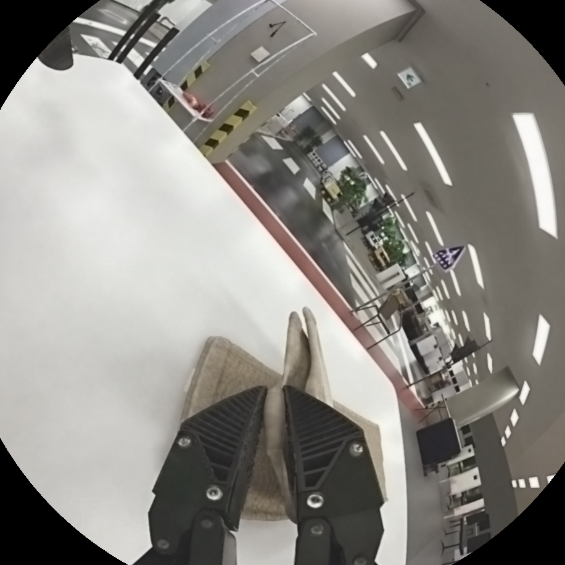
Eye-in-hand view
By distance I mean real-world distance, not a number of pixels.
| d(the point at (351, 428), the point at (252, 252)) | 31 centimetres |
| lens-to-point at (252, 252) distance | 35 centimetres |
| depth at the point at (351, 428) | 7 centimetres |
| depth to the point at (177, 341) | 18 centimetres |
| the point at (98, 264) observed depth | 15 centimetres |
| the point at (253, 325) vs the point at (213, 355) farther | the point at (253, 325) |
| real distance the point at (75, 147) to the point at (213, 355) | 27 centimetres |
